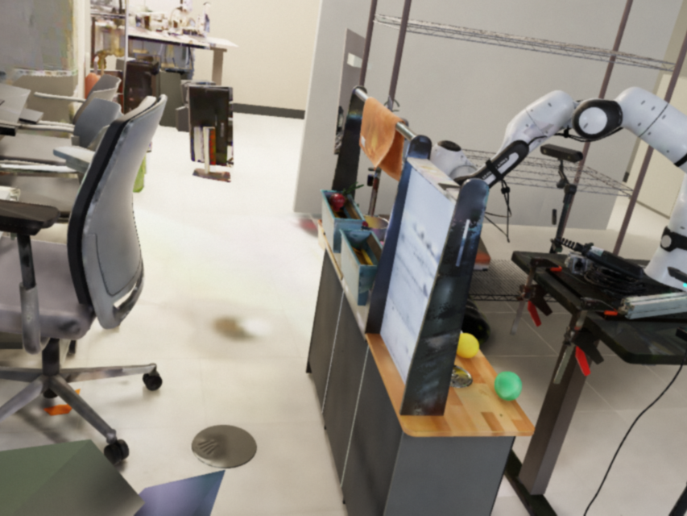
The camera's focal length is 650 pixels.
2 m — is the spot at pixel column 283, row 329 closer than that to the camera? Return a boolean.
false
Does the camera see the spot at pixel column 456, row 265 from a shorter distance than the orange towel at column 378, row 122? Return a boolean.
true
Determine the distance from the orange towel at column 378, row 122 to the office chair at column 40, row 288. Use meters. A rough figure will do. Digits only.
1.1
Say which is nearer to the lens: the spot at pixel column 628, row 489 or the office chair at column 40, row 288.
office chair at column 40, row 288
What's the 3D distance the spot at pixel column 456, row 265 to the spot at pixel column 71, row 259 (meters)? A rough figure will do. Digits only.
1.0
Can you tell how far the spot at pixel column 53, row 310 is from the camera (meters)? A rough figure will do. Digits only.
1.7
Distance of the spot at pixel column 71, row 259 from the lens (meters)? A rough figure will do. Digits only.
1.6
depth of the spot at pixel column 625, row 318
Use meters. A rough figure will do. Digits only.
1.7
